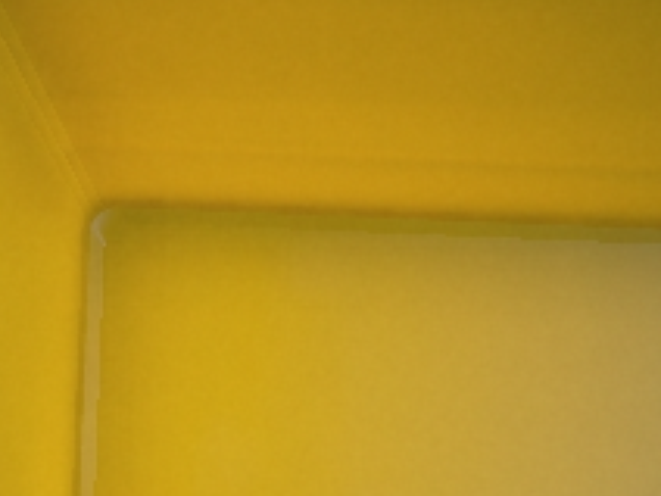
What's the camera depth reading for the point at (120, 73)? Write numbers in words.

eighty-eight millimetres

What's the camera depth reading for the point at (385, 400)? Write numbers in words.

one hundred forty-one millimetres

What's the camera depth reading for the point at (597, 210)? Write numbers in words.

one hundred thirty-seven millimetres

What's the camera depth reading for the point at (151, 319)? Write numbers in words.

one hundred forty millimetres

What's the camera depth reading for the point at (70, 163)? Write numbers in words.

one hundred sixteen millimetres

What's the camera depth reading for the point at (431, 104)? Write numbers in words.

ninety-five millimetres

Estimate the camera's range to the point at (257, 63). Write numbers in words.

eighty-five millimetres

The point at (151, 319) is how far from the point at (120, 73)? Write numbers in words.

fifty-three millimetres

